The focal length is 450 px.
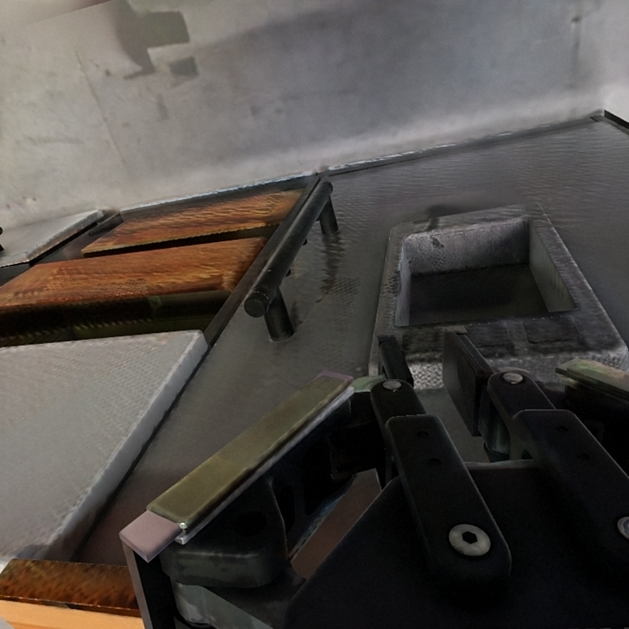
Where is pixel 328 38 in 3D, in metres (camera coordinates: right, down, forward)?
(0.016, -0.330, 0.536)

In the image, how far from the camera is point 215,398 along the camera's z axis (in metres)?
0.238

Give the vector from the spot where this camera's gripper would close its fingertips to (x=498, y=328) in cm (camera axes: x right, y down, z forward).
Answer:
(4.5, -0.9, 3.8)

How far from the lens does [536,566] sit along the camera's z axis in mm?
69

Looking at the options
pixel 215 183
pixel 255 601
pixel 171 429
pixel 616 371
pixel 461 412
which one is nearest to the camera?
pixel 255 601

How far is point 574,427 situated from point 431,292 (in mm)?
233

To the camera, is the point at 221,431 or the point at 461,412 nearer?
the point at 461,412

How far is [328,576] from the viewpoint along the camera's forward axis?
0.070m

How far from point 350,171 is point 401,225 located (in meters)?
0.260

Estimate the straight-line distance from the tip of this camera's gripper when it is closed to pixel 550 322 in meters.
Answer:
0.075

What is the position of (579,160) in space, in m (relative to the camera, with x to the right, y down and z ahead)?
(0.239, -0.138, 0.403)

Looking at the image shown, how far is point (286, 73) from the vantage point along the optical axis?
0.566 meters

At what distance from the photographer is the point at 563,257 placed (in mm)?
247

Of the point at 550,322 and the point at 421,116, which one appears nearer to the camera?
the point at 550,322

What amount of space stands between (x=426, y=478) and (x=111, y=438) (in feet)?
0.580

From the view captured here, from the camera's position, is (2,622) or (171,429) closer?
(171,429)

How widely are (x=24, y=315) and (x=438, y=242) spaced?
47.6 cm

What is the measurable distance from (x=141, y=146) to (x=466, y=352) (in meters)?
0.653

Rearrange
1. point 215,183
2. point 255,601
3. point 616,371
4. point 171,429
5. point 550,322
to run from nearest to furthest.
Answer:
point 255,601 → point 616,371 → point 550,322 → point 171,429 → point 215,183

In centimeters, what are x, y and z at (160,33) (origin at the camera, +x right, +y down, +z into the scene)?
(-19.7, -35.8, 57.1)

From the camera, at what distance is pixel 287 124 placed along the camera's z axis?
23.62 inches

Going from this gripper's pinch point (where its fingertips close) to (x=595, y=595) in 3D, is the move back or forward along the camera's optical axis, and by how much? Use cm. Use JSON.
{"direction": "back", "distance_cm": 10.4}

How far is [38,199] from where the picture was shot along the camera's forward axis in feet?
2.449

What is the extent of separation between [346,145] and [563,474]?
1.898 ft

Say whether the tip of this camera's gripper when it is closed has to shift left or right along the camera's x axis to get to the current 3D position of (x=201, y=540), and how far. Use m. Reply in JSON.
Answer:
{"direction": "left", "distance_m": 0.059}

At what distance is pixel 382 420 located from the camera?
10.7 centimetres

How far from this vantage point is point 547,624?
61 mm
